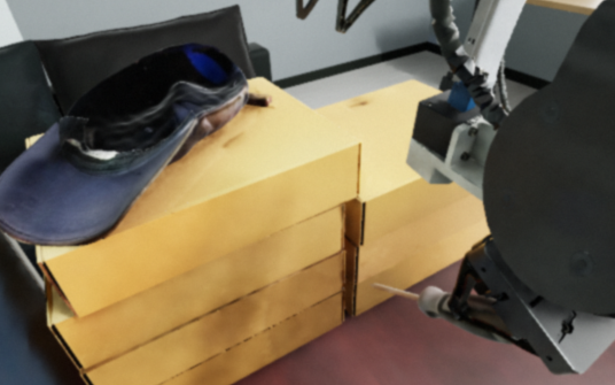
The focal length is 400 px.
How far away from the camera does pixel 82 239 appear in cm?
27.9

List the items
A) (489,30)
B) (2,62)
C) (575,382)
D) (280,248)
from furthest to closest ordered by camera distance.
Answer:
1. (2,62)
2. (489,30)
3. (575,382)
4. (280,248)

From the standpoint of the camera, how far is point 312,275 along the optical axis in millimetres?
431

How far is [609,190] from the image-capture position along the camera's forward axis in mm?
90

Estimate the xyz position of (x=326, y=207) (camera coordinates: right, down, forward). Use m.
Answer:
(0.018, 0.015, 0.394)

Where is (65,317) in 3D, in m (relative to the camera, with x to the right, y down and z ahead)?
(-0.185, 0.096, 0.306)

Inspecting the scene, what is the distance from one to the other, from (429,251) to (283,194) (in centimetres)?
26.4

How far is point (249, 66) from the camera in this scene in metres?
1.799

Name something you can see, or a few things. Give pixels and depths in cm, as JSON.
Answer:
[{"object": "dark cap", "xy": [152, 106], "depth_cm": 44.7}, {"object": "cardboard box", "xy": [379, 253], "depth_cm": 47.3}]

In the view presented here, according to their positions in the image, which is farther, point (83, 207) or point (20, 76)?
point (20, 76)

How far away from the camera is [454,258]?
58.2 centimetres

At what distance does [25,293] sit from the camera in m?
0.383

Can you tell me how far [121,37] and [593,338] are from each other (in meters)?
1.713

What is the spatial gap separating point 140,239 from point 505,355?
42.2 cm

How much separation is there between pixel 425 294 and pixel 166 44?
1568 millimetres

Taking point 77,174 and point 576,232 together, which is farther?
point 77,174

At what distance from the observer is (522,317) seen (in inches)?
7.17

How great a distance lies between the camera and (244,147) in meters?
0.377
